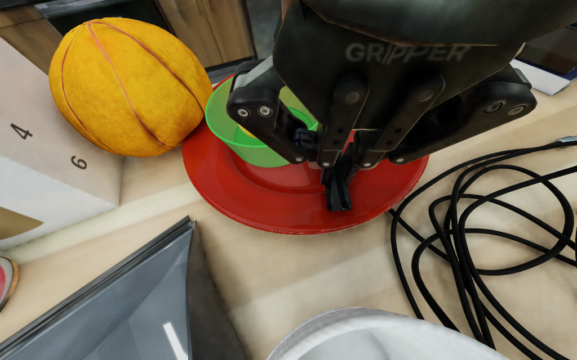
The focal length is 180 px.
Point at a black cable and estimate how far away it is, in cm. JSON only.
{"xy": [462, 253], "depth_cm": 12.7}
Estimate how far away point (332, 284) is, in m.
0.14
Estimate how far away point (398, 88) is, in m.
0.07
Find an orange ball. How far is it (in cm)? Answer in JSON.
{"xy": [136, 75], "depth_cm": 14.6}
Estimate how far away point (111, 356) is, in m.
0.12
